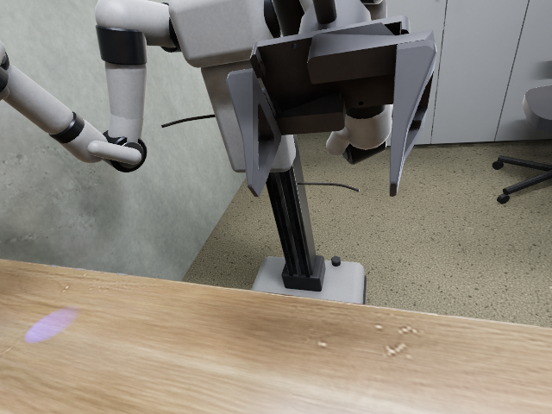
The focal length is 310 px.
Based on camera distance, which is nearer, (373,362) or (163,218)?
(373,362)

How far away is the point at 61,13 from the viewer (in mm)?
1057

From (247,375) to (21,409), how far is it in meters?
0.281

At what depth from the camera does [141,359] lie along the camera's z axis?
394mm

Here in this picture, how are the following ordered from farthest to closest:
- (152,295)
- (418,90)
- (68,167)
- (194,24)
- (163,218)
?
(163,218) > (68,167) > (194,24) > (152,295) > (418,90)

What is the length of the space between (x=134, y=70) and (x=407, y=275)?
137.4 cm

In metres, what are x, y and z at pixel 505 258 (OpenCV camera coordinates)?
(1.068, 0.239, 1.425)

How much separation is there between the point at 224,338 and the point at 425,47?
0.374 metres

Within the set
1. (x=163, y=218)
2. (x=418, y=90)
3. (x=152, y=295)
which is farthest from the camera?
(x=163, y=218)

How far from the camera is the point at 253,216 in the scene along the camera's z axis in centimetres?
206.5

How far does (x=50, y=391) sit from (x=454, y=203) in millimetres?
1944

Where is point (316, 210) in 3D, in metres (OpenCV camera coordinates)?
(0.259, 0.025, 1.978)

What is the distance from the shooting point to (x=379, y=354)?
0.341 meters

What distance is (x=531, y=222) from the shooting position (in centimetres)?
156.5

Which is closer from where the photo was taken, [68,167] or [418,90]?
[418,90]

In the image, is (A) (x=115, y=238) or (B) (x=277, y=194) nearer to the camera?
(B) (x=277, y=194)

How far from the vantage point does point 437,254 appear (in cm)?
151.5

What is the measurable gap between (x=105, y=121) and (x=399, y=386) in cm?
133.4

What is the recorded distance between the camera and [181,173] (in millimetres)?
1702

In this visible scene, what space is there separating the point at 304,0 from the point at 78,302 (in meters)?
0.534

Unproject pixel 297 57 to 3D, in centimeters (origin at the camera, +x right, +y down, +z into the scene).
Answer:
(1.5, -10.3, 21.1)

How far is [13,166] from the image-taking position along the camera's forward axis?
3.038 ft

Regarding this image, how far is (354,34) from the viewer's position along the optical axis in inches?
7.35
